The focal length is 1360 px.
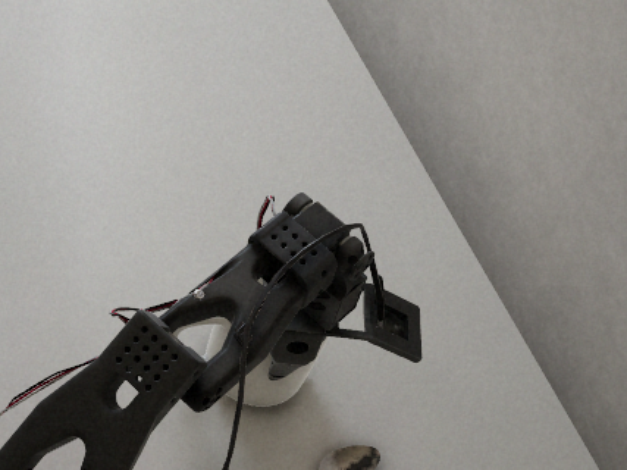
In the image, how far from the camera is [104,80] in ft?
4.065

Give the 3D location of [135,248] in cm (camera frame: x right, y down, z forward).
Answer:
(-14.7, 1.1, 111.9)

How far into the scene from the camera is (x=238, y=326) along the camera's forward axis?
81.3 centimetres

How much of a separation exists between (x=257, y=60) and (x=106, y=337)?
380mm

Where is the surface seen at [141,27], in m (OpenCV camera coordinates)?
(-0.165, -0.199, 1.302)

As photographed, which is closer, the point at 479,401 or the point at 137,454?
the point at 137,454

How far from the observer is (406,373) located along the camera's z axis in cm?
111.7

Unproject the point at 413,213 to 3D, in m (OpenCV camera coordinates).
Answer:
(0.092, -0.020, 1.244)

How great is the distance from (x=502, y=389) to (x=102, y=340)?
1.107 ft

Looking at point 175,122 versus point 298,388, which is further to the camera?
point 175,122

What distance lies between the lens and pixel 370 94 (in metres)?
1.337

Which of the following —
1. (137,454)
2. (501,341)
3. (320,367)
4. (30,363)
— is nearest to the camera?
(137,454)

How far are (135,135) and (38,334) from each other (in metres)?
0.241

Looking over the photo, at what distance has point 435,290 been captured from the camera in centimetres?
118.9

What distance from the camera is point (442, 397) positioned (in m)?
1.112

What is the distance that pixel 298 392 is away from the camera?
1072 millimetres

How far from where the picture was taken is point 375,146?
4.230ft

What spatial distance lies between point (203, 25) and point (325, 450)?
0.483m

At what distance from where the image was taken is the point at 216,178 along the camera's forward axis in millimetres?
1199

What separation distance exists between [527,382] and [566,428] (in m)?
0.050

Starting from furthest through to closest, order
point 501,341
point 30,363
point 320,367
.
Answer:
point 501,341 → point 320,367 → point 30,363

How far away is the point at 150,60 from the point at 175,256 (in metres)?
0.237

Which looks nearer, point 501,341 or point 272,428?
point 272,428
